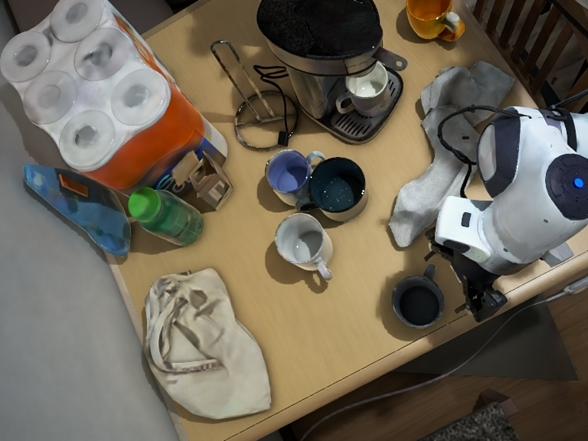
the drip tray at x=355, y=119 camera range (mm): 1200
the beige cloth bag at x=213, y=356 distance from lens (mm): 1089
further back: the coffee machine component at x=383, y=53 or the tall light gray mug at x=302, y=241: tall light gray mug
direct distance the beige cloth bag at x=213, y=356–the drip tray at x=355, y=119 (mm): 530
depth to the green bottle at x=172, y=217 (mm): 1107
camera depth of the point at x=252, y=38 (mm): 1317
